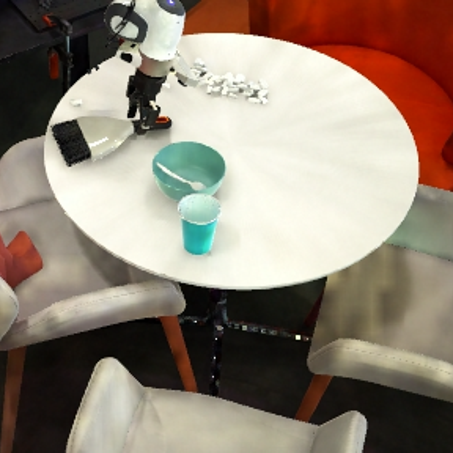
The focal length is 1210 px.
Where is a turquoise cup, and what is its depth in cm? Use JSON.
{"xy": [197, 243], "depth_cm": 265.6}
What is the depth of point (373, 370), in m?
2.748
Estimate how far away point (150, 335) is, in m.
3.479
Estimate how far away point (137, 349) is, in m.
3.441
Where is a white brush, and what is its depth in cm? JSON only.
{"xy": [98, 134], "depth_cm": 290.9}
